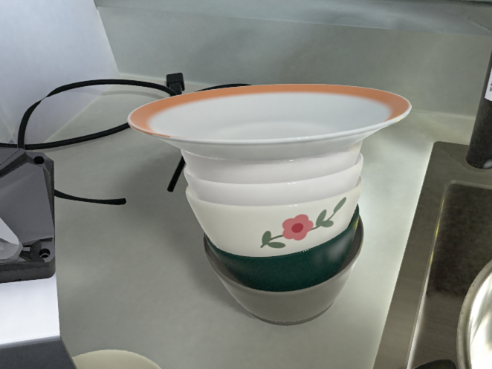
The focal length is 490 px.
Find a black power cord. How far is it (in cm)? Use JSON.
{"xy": [46, 145], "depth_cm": 58.8}
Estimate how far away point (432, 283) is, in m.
0.62
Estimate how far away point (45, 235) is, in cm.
10.1
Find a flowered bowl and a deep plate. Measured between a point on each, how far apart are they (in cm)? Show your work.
Flowered bowl: at (319, 217), depth ≈ 31.5 cm
Deep plate: at (316, 119), depth ≈ 39.9 cm
Gap in the image plane ≈ 8.0 cm
Depth gap = 39.9 - 31.5 = 8.4 cm
Total distance = √(gap in the image plane² + depth gap²) = √(8.0² + 8.4²) = 11.6 cm
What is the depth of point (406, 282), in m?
0.42
